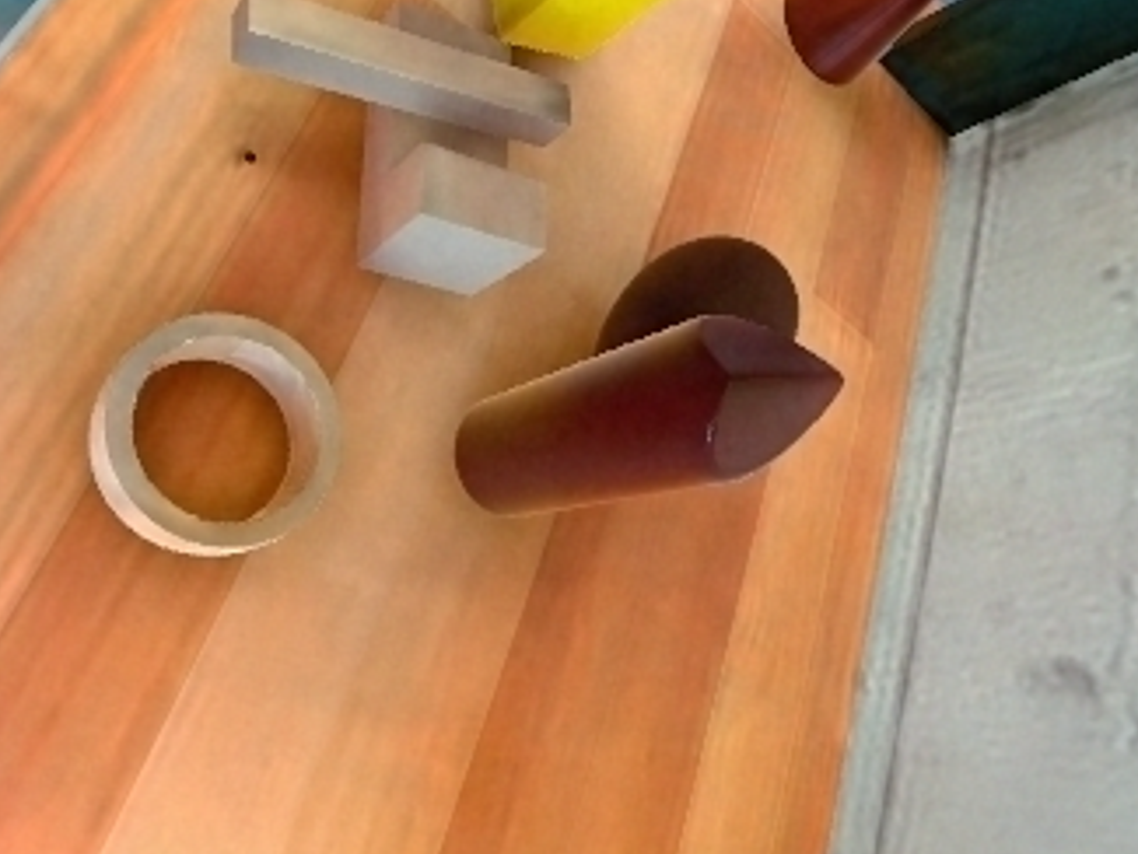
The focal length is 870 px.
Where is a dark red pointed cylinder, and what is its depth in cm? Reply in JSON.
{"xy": [583, 428], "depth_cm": 14.8}
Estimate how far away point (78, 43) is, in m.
0.16
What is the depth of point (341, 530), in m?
0.17
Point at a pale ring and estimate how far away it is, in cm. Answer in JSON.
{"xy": [316, 456], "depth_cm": 15.3}
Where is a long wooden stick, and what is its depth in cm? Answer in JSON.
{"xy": [365, 61], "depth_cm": 16.2}
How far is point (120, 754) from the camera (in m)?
0.14
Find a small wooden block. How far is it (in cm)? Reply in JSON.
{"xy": [439, 190], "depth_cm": 16.1}
